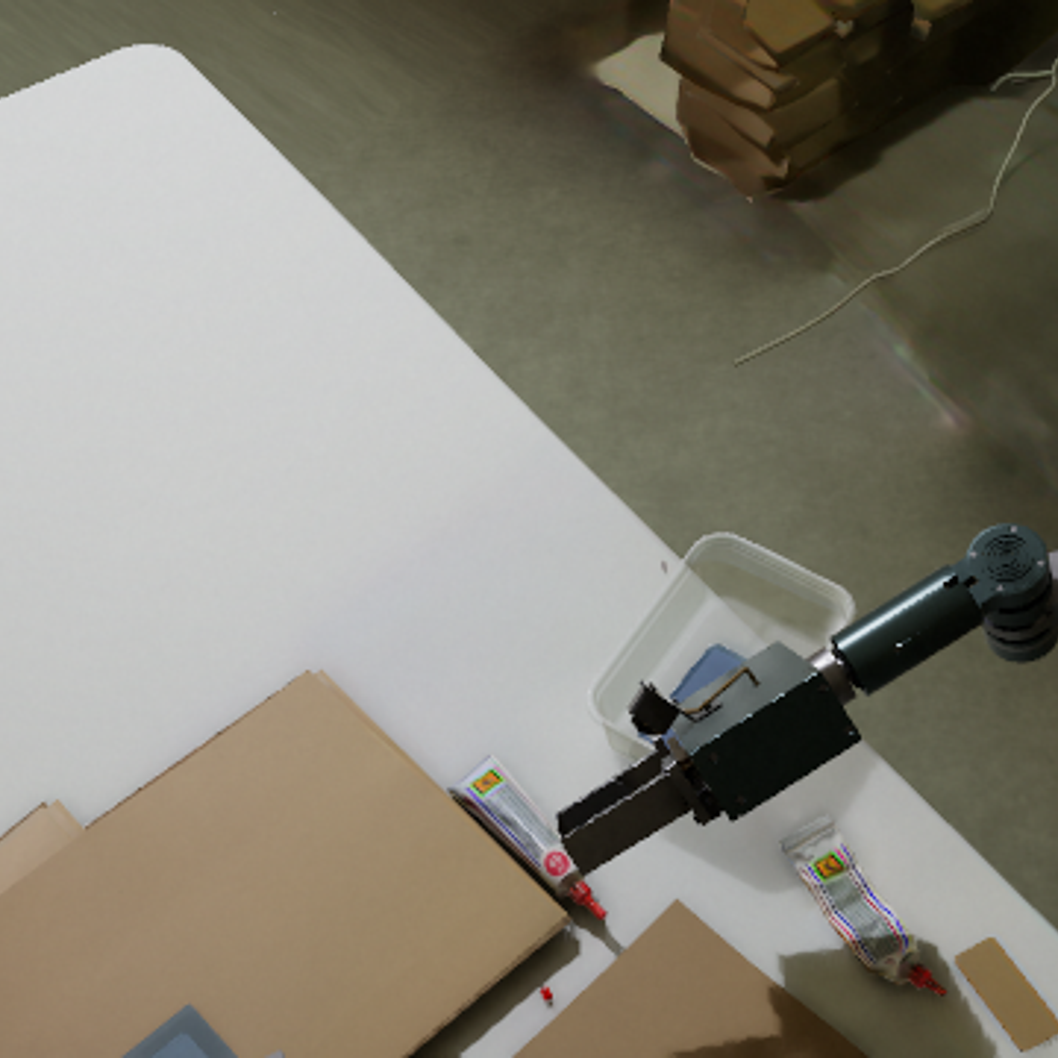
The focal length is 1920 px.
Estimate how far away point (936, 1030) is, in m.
1.158
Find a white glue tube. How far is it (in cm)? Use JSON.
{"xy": [521, 833], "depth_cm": 121.5}
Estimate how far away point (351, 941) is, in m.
1.166
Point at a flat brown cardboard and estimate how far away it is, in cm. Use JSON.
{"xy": [77, 950], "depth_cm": 115.8}
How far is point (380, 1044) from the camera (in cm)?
112.6
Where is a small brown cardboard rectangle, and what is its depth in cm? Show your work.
Pixel: (1035, 1015)
Opposite edges: (973, 946), (1043, 1040)
Span in the image = √((1043 − 973)² + (1040 − 946)²) = 117 px
True span ≈ 7.0 cm
Distance from the camera = focal length × true span / span in the image = 1920 × 7.0 / 117 = 114.9 cm
